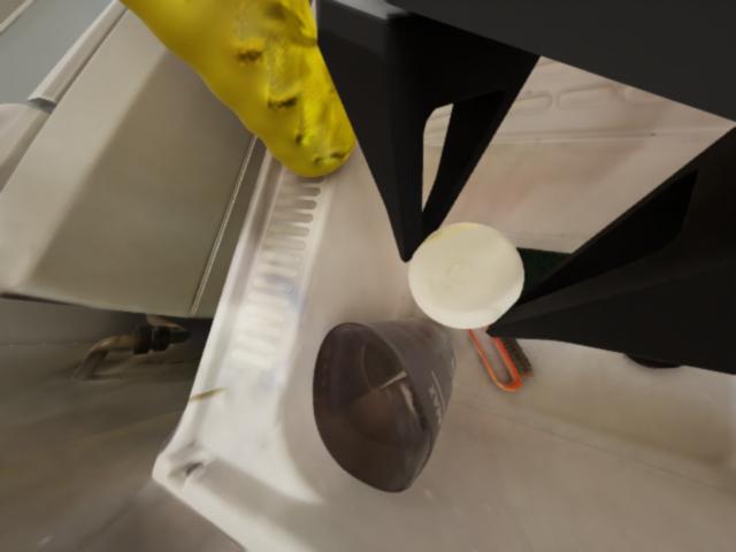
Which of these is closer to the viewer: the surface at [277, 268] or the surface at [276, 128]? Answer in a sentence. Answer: For the surface at [277, 268] versus the surface at [276, 128], closer to the camera is the surface at [276, 128].
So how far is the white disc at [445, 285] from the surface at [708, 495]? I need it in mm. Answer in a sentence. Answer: distance from the white disc at [445, 285] to the surface at [708, 495] is roughly 368 mm
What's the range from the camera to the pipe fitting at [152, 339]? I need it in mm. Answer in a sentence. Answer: The range from the camera to the pipe fitting at [152, 339] is 254 mm.
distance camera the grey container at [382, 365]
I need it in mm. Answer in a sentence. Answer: The distance from the camera to the grey container at [382, 365] is 236 mm.
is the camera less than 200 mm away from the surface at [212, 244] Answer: No.
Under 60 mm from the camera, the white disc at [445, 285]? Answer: No.
